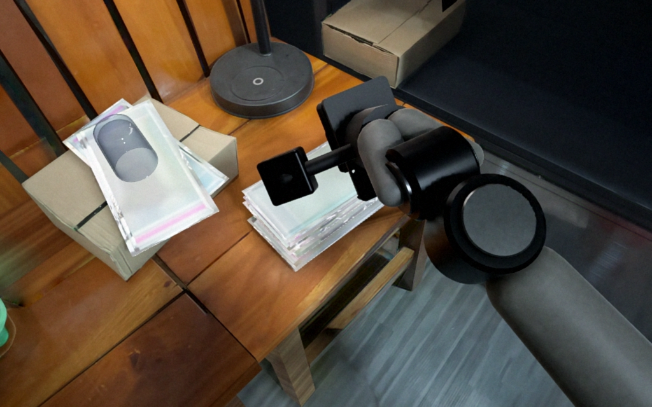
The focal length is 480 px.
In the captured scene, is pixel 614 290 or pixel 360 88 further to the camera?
pixel 614 290

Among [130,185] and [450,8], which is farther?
[450,8]

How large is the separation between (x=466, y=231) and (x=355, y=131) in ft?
0.503

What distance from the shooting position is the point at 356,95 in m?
0.433

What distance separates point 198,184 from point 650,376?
1.444ft

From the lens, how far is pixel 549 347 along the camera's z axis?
283 millimetres

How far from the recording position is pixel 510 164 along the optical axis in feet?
2.378

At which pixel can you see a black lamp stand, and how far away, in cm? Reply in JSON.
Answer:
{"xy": [234, 78], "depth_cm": 74.4}

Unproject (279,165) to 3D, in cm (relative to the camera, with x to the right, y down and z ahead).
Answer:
(-4.0, -3.3, 41.4)

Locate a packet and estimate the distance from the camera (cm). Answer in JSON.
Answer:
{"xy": [136, 212], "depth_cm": 52.1}

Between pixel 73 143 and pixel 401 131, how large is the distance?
0.428m

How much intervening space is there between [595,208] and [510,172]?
12.6 cm

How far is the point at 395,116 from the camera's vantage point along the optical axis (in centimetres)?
38.1

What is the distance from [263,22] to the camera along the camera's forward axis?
0.734 metres

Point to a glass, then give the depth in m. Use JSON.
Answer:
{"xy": [123, 135], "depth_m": 0.494}

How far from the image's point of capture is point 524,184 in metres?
0.728

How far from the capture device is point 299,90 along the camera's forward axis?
722 mm

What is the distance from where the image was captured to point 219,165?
60.0 cm

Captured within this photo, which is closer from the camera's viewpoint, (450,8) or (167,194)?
(167,194)

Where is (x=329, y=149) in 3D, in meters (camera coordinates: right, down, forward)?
(0.005, -0.070, 0.618)
